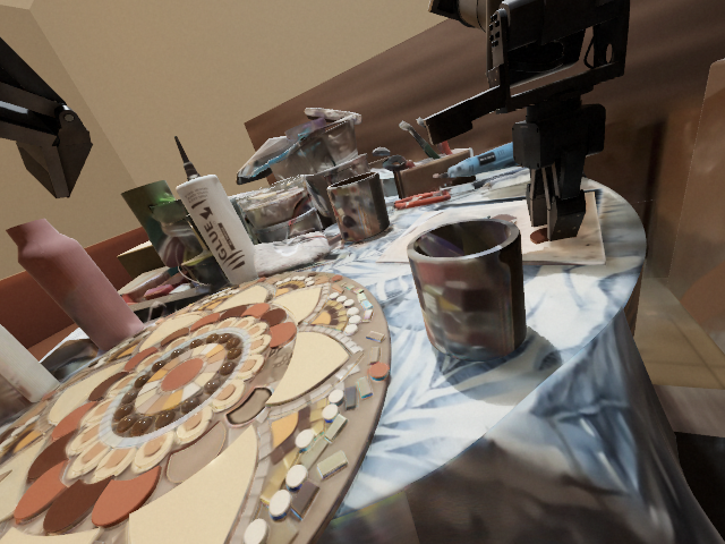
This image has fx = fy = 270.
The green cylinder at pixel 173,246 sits 570 millimeters from the camera.
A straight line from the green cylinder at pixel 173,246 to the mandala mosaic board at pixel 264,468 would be 553 millimeters long.
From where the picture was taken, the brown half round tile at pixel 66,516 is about 187 millimeters away.
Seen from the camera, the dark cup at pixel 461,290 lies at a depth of 199 millimeters.
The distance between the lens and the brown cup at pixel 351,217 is 555 millimeters.
